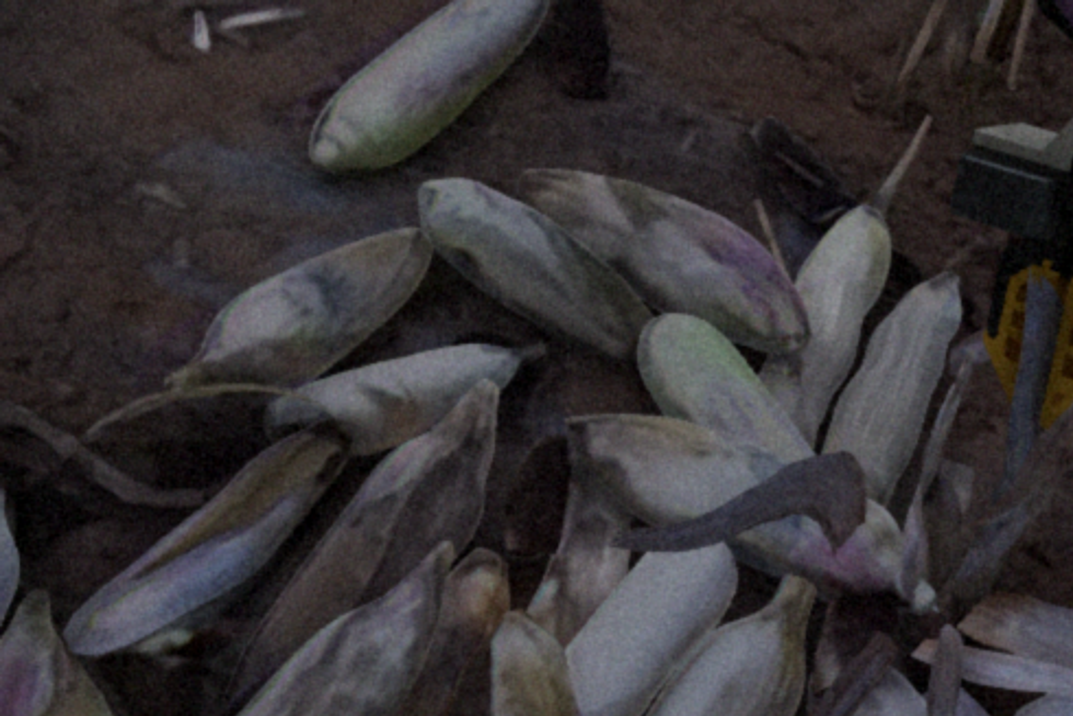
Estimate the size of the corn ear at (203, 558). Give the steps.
Physical size ≈ 18.8 cm
Endpoints: (91, 654), (352, 432)
Apparent size = sqrt((352 - 91)^2 + (654 - 432)^2) = 343 px
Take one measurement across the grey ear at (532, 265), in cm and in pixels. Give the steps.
Physical size ≈ 5.7 cm
Endpoints: (506, 306), (559, 225)
Apparent size = sqrt((559 - 506)^2 + (306 - 225)^2) = 97 px
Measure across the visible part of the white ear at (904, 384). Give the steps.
Physical size ≈ 4.3 cm
Endpoints: (860, 367), (930, 394)
Apparent size = sqrt((930 - 860)^2 + (394 - 367)^2) = 75 px
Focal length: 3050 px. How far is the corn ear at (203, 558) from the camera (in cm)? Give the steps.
Distance from the camera = focal length * physical size / apparent size = 3050 * 18.8 / 343 = 167.2 cm
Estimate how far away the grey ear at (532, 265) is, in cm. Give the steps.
Distance from the camera = focal length * physical size / apparent size = 3050 * 5.7 / 97 = 179.2 cm
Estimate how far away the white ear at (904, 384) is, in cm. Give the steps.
Distance from the camera = focal length * physical size / apparent size = 3050 * 4.3 / 75 = 174.9 cm
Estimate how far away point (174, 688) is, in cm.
155.7
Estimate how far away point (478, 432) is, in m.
1.654
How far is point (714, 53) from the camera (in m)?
2.031
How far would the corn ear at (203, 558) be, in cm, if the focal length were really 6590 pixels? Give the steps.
Distance from the camera = focal length * physical size / apparent size = 6590 * 18.8 / 343 = 361.2 cm
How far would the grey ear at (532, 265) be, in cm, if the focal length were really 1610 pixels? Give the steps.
Distance from the camera = focal length * physical size / apparent size = 1610 * 5.7 / 97 = 94.6 cm
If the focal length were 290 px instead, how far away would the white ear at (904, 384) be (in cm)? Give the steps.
Distance from the camera = focal length * physical size / apparent size = 290 * 4.3 / 75 = 16.6 cm
